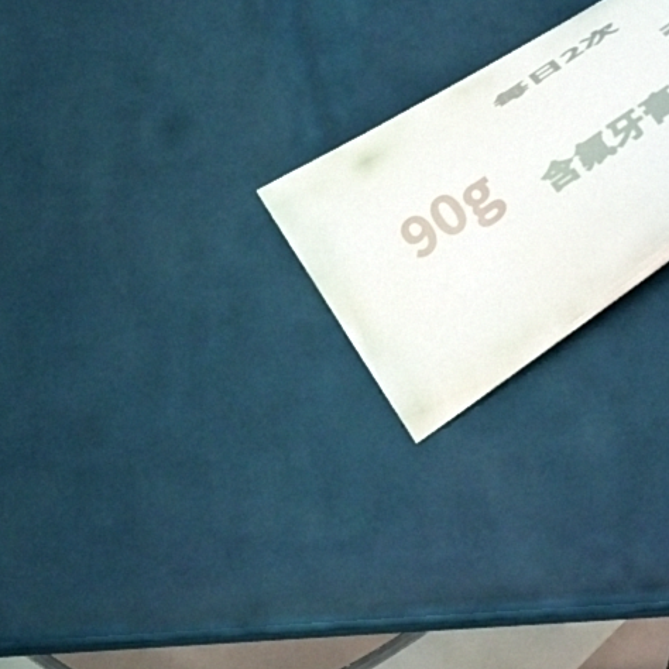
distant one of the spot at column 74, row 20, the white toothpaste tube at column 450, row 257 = The spot at column 74, row 20.
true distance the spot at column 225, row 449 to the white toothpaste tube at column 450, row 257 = 4.8 cm.
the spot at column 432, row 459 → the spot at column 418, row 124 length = 5.7 cm.
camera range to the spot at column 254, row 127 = 18.1 cm.
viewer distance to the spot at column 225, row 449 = 16.2 cm.
